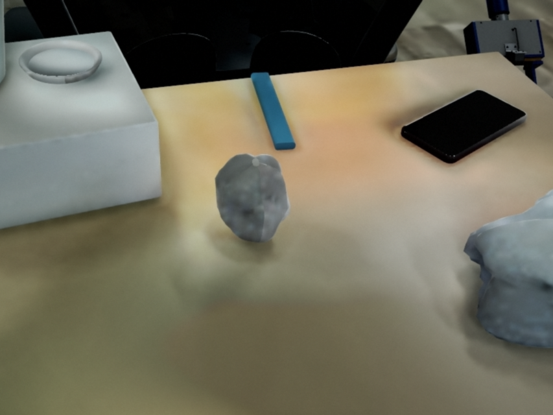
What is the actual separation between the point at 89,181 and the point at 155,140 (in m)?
0.068

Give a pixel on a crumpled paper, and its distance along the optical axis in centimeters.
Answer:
(245, 200), 58.4 centimeters

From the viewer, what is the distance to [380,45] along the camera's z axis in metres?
0.963

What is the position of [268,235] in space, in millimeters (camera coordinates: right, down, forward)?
(-7, 24, 610)

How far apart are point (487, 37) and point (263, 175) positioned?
103.7 centimetres

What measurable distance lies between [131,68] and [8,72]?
282mm

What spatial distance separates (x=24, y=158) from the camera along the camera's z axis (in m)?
0.590

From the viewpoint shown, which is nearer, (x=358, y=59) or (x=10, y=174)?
(x=10, y=174)

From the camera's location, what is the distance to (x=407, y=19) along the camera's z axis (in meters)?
0.927

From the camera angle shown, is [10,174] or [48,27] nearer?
[10,174]

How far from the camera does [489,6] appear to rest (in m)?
1.496

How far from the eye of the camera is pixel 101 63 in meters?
0.691

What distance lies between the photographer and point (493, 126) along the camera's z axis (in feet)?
2.605

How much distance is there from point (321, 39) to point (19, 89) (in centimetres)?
43.7

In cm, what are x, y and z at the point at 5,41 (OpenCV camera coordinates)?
(-42.7, -26.1, 114.0)

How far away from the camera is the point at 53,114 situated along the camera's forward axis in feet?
2.026

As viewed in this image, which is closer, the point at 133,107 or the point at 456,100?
the point at 133,107

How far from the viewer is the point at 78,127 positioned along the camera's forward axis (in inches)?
23.82
